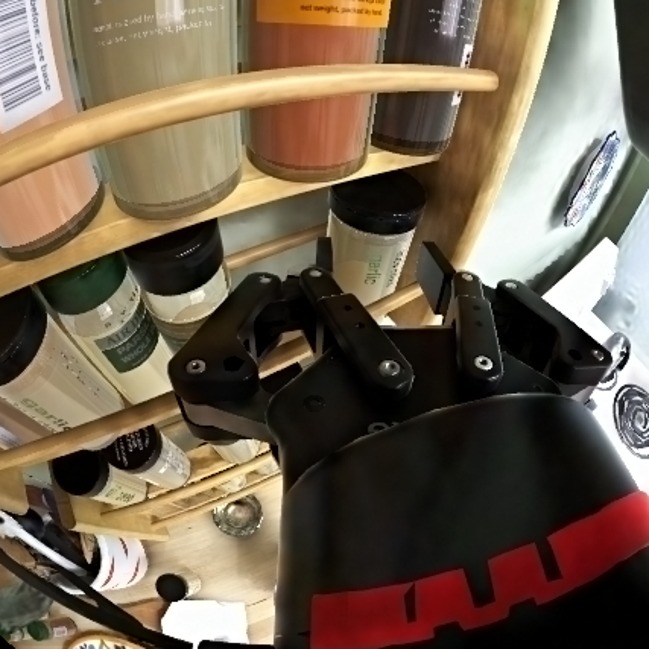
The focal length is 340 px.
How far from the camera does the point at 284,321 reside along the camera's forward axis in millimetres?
129

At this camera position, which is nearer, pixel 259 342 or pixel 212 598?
pixel 259 342

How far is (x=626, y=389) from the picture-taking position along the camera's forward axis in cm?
73.7

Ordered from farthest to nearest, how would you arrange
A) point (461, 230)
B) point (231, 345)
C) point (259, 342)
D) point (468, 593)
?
point (461, 230) > point (259, 342) > point (231, 345) > point (468, 593)

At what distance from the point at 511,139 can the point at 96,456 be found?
0.324 m

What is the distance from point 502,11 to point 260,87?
0.107 m

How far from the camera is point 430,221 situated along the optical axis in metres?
0.175

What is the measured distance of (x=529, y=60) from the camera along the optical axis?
0.084 meters

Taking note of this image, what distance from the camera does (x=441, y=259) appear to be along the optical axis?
147 mm

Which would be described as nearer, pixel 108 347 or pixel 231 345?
pixel 231 345

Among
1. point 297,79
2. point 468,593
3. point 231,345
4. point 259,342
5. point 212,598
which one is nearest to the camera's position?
point 468,593

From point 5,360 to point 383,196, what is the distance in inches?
6.94

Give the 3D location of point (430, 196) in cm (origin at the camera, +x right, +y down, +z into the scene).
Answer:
(5.7, -6.6, 16.7)

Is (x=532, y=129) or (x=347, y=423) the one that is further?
(x=532, y=129)

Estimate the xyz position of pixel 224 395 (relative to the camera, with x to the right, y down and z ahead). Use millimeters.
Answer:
(-25, 19, 84)

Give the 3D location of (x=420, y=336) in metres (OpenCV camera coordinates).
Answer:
(0.029, 0.004, 0.102)

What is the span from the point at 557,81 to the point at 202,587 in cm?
90.9

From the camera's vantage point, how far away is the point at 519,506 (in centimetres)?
3.3

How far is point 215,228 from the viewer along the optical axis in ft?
0.378

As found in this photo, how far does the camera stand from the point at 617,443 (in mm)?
644

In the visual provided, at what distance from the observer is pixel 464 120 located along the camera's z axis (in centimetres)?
12.5

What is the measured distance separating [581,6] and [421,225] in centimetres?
34.4
